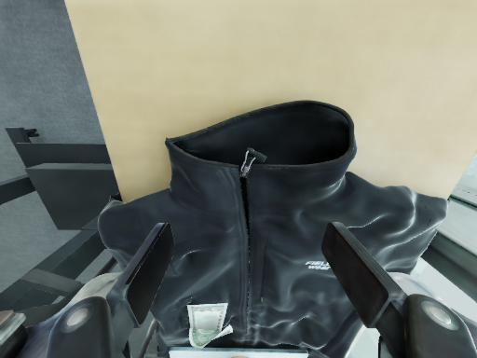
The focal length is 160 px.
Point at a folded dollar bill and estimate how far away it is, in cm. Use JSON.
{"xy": [204, 315], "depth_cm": 28.6}
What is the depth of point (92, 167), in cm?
77.0
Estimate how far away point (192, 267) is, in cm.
23.9
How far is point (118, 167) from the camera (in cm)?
21.0
